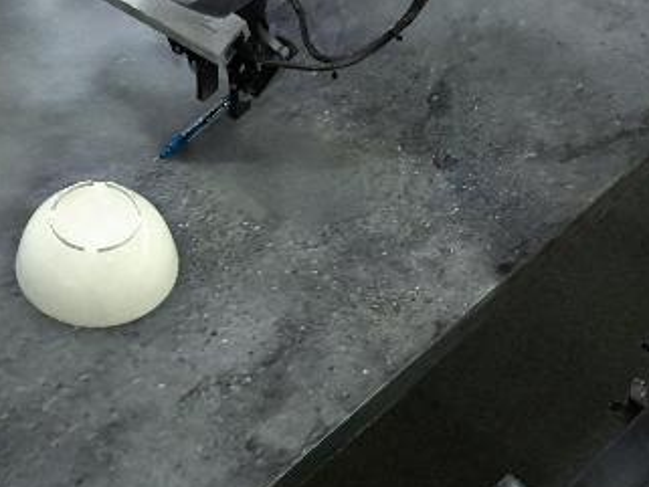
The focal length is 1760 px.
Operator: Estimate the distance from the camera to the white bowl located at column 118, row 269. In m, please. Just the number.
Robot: 1.36
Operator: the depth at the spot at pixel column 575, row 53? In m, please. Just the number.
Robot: 1.63
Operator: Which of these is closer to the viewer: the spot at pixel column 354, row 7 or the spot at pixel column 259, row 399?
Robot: spot at pixel column 259, row 399
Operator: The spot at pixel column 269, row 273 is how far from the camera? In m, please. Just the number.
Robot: 1.43
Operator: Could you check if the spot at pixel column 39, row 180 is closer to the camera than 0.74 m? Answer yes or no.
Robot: no
